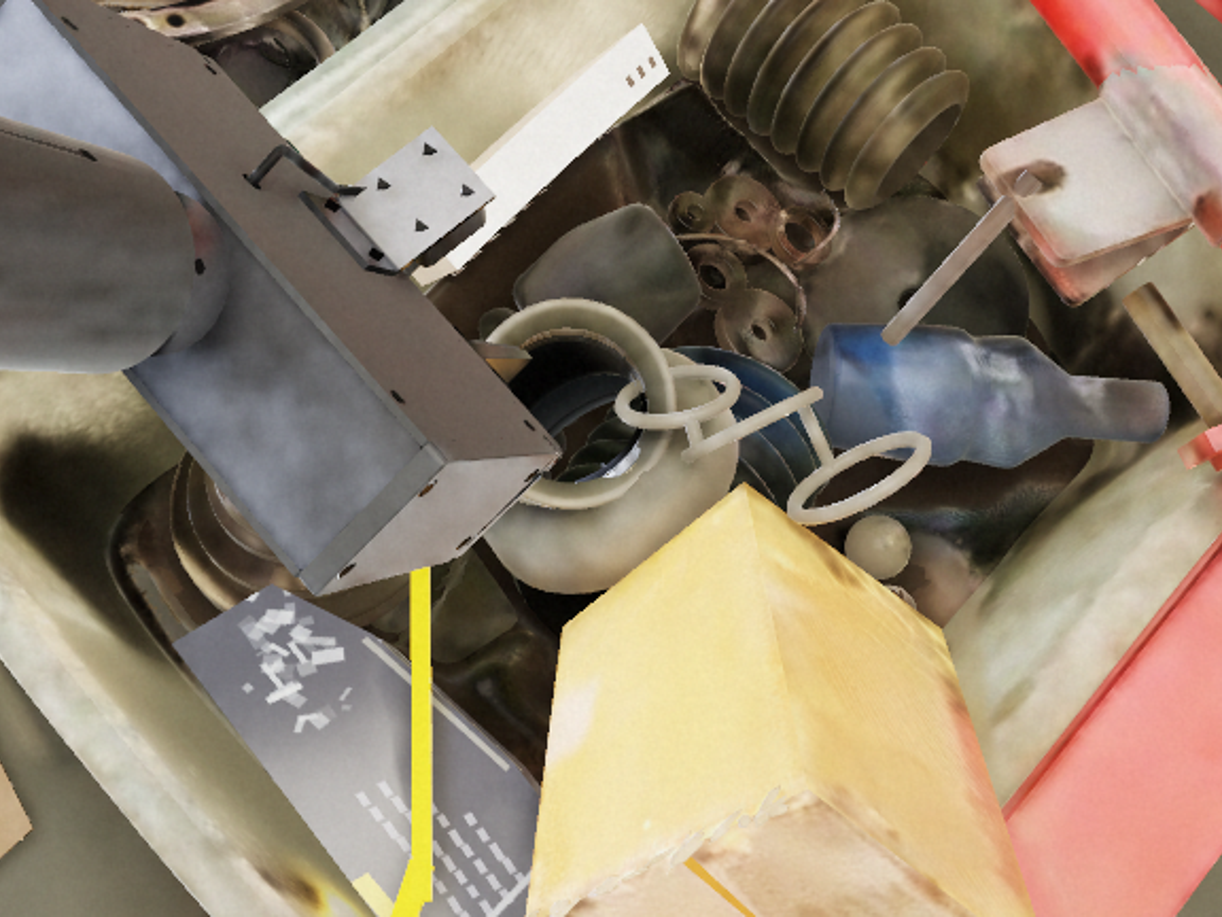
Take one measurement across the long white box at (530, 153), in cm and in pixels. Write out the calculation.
True size ~ 2.8 cm
Edges: (509, 130), (553, 177)
Apparent size = sqrt((553 - 509)**2 + (177 - 130)**2) = 64 px
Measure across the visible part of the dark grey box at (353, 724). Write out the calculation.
True size ~ 6.0 cm
Edges: (276, 783), (411, 681)
Apparent size = sqrt((411 - 276)**2 + (783 - 681)**2) = 169 px
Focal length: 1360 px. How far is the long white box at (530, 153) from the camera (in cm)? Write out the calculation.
Distance = focal length * true size / apparent size = 1360 * 2.8 / 64 = 59.5 cm
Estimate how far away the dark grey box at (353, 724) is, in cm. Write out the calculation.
Distance = focal length * true size / apparent size = 1360 * 6.0 / 169 = 48.3 cm
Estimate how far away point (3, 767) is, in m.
0.624
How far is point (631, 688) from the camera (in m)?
0.491
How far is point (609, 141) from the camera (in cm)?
65.9
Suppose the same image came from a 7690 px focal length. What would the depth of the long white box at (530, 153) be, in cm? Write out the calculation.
Distance = focal length * true size / apparent size = 7690 * 2.8 / 64 = 336.4 cm
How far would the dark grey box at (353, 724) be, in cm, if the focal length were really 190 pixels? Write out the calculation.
Distance = focal length * true size / apparent size = 190 * 6.0 / 169 = 6.7 cm
